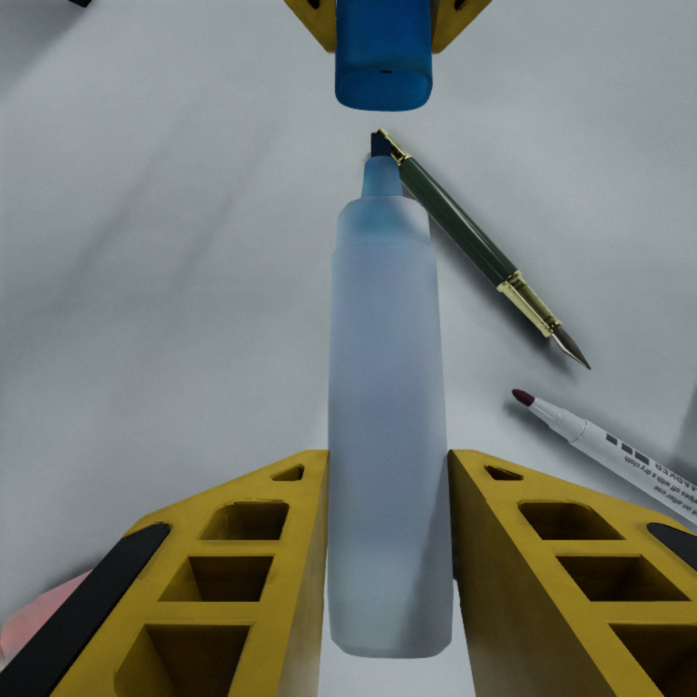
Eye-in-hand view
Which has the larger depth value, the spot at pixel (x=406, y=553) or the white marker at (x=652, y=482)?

The white marker at (x=652, y=482) is farther.

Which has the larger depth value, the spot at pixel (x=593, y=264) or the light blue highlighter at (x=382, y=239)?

The spot at pixel (x=593, y=264) is farther.

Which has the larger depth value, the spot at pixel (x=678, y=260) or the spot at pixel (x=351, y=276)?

The spot at pixel (x=678, y=260) is farther.

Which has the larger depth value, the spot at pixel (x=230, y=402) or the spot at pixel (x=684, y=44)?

The spot at pixel (x=684, y=44) is farther.

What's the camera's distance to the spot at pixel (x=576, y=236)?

Approximately 19.9 cm.

